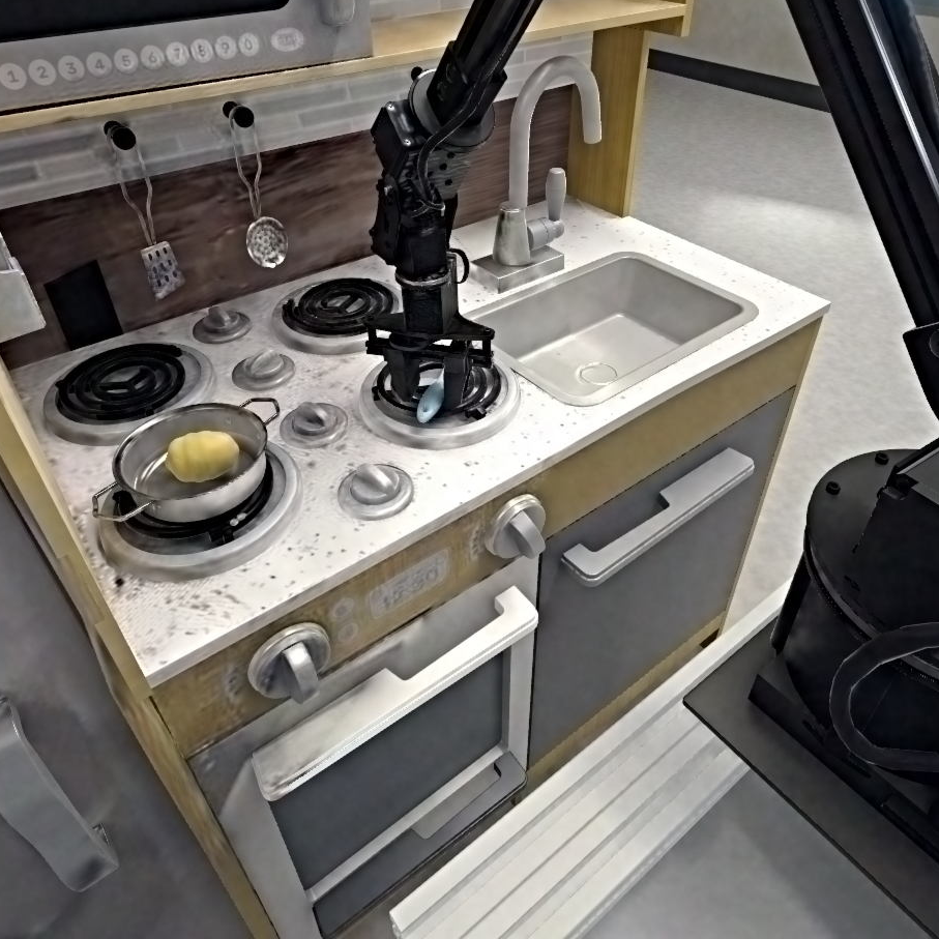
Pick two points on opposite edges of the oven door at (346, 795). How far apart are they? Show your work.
Actual size: about 30.0 cm
Opposite edges: (240, 861), (530, 683)
Size in pixels = sqrt((530 - 240)^2 + (861 - 683)^2) = 340 px
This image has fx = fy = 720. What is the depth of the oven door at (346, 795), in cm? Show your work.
Depth = focal length * actual size / size in pixels = 720 * 30.0 / 340 = 63.5 cm
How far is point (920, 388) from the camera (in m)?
1.639
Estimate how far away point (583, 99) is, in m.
0.742
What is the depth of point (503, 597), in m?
0.609
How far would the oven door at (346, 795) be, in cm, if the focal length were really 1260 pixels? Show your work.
Depth = focal length * actual size / size in pixels = 1260 * 30.0 / 340 = 111.2 cm
